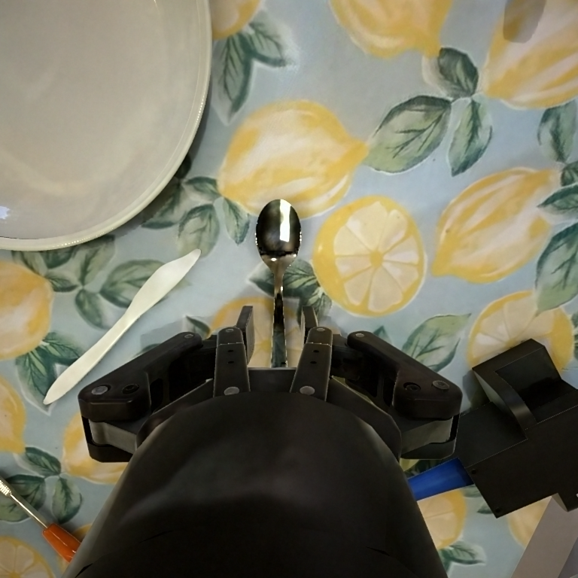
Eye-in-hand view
Relative to the camera, the surface at [18, 71] sits at a depth of 0.191 metres.
Between the surface at [364, 106] and the surface at [476, 573], the more distant from the lens is the surface at [476, 573].
The steel teaspoon at pixel [283, 228] and the thin white utensil at pixel [148, 296] sit about 0.101 metres from each other.
